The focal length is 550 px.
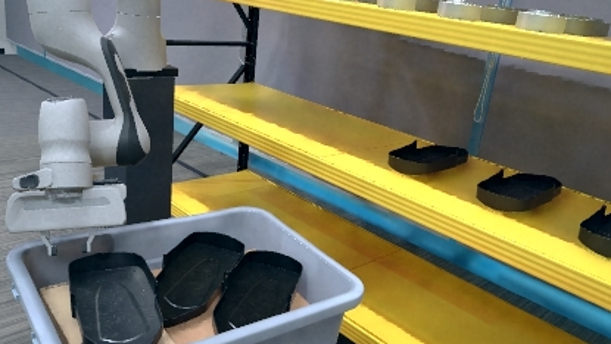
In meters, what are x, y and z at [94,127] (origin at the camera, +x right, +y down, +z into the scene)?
(-0.417, -0.089, 1.118)

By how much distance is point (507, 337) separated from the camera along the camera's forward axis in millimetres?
1497

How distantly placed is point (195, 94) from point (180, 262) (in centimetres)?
98.5

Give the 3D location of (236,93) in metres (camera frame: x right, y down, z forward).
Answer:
(-0.272, -0.311, 2.193)

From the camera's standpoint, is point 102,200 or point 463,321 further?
point 463,321

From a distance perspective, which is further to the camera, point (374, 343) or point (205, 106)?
point (205, 106)

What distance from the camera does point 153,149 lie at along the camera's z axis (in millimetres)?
1567

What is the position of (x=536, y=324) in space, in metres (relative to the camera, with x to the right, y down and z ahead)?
(0.679, 0.448, 1.574)

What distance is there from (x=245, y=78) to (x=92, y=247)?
1430 mm

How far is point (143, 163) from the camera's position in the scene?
1.560m

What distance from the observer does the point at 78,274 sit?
1.096 meters

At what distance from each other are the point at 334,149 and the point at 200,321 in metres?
0.693

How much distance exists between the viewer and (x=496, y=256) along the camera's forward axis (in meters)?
1.129

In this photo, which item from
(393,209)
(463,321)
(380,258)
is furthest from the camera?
(380,258)

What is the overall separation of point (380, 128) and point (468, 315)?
0.690 m

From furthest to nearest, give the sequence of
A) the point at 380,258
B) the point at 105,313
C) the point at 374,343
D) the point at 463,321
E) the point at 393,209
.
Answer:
the point at 380,258 → the point at 463,321 → the point at 374,343 → the point at 393,209 → the point at 105,313

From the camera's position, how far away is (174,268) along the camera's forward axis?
1215mm

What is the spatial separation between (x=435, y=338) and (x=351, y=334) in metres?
0.227

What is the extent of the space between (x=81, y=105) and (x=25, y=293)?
1.154 feet

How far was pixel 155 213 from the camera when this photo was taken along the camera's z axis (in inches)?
64.46

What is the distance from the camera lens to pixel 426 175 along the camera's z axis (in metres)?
1.455

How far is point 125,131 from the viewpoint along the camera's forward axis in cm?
110.8

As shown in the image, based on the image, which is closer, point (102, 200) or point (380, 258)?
point (102, 200)
